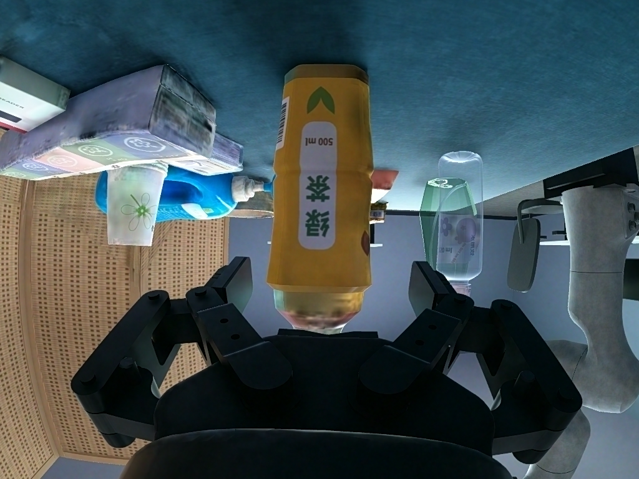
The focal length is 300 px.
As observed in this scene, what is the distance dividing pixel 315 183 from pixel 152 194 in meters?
0.218

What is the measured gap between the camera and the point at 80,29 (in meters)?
0.098

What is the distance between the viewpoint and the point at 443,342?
72 mm

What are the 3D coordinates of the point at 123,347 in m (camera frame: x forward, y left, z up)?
(0.072, 0.059, -0.032)

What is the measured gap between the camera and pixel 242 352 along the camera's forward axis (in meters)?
0.066

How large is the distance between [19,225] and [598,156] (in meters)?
1.421

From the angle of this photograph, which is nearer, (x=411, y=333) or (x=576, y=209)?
(x=411, y=333)

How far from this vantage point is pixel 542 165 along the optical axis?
12.41 inches

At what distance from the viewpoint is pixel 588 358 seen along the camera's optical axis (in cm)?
32.2

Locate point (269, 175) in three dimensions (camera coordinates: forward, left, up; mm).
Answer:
(466, 81, 103)

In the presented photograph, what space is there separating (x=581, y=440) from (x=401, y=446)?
63.9 cm

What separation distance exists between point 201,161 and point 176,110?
0.383 ft

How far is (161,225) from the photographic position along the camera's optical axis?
95.5cm

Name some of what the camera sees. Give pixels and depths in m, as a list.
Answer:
- paper cup [135, 203]: 0.268 m
- clear water bottle [462, 214]: 0.302 m
- yellow tea bottle [334, 162]: 0.159 m

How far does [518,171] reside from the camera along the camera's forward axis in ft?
1.178

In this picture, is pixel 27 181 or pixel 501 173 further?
pixel 27 181

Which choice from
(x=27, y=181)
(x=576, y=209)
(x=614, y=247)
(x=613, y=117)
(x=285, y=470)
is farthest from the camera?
(x=27, y=181)

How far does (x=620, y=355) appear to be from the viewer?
273mm
